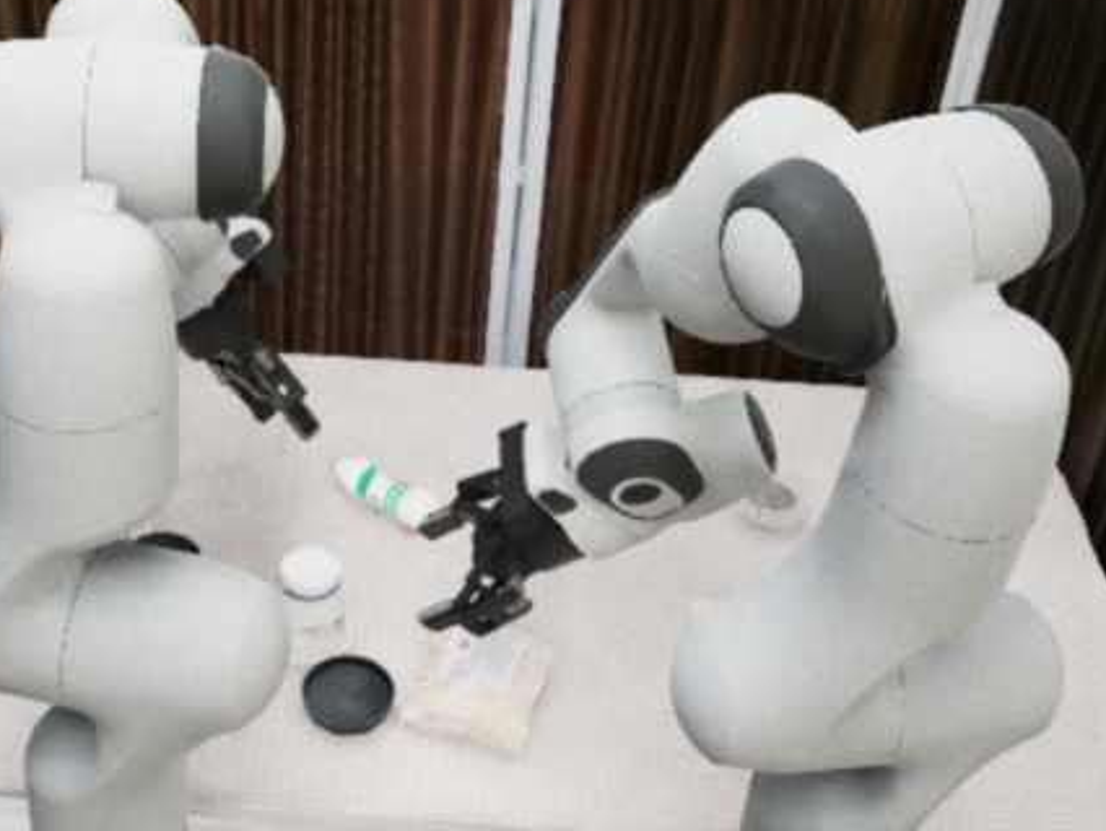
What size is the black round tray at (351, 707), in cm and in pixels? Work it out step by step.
Actual span: about 8.2 cm
Edge pixels: (301, 695), (394, 695)
Span in pixels = 394 - 301 = 93 px
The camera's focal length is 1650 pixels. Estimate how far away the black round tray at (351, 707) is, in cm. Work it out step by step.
Distance from the camera = focal length * actual span / span in pixels = 1650 * 8.2 / 93 = 145.5 cm
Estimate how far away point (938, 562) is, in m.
0.925
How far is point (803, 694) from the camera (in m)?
0.999
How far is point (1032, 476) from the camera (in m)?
0.892
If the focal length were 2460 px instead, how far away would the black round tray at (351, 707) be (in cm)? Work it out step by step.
Distance from the camera = focal length * actual span / span in pixels = 2460 * 8.2 / 93 = 216.9 cm
